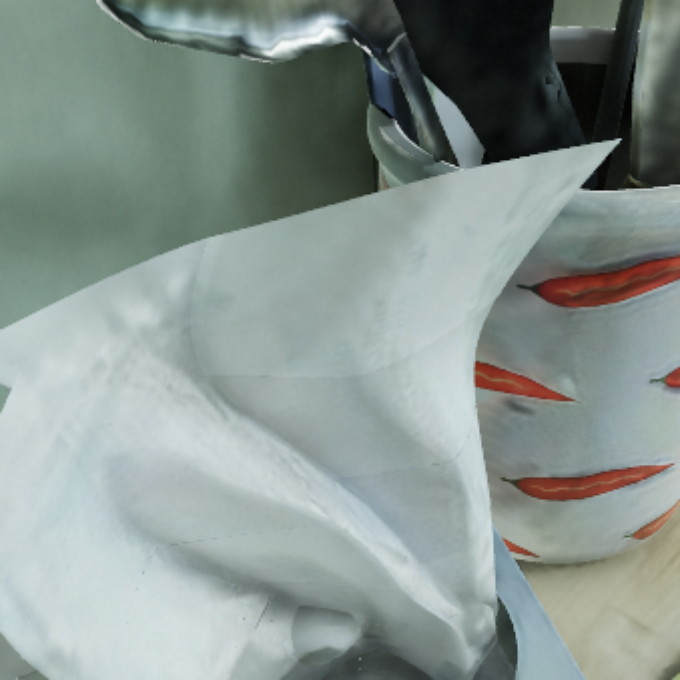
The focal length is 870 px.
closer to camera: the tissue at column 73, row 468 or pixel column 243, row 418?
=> tissue at column 73, row 468
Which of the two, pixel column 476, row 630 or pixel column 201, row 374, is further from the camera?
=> pixel column 476, row 630
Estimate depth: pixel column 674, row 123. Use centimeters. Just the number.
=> 28.5
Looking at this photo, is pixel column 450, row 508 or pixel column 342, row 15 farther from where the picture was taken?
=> pixel column 342, row 15
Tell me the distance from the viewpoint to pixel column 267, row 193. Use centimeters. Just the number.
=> 32.0
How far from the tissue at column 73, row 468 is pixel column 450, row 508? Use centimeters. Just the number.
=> 8.1
